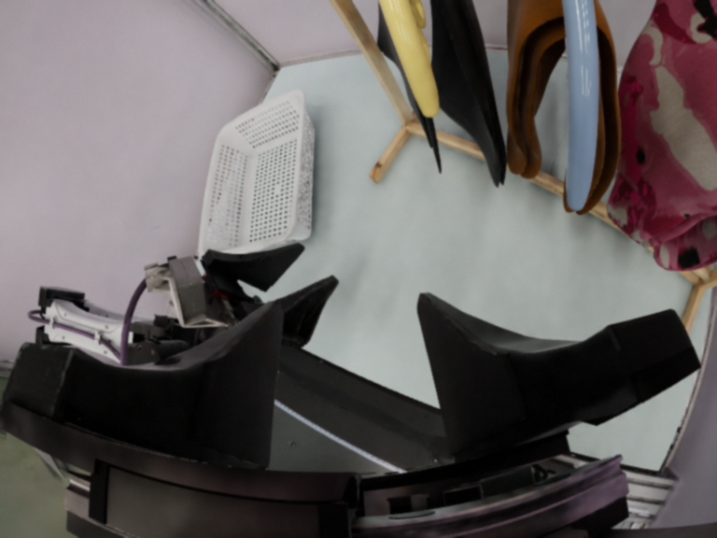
Give me the depth of the wooden clothes rack at x=368, y=48. Use a full sentence.
The depth of the wooden clothes rack at x=368, y=48 is 35.7 cm.

What distance separates the brown trousers at x=539, y=45 from the camera? Use a full sentence.
The scene depth at the brown trousers at x=539, y=45 is 10.3 cm.

How far is the point at x=535, y=259 from where the picture was taken? Use a full sentence.
The point at x=535, y=259 has a depth from the camera of 42.2 cm.

What margin of depth does the white plastic basket at x=246, y=219 have over the yellow hanger at x=417, y=50? Use a full sentence.
The white plastic basket at x=246, y=219 sits deeper in the scene than the yellow hanger at x=417, y=50, by 59.4 cm.

If I'm looking through this camera, how far away is the blue hanger at x=583, y=164? Use a full sentence.
The blue hanger at x=583, y=164 sits 9.2 cm from the camera.

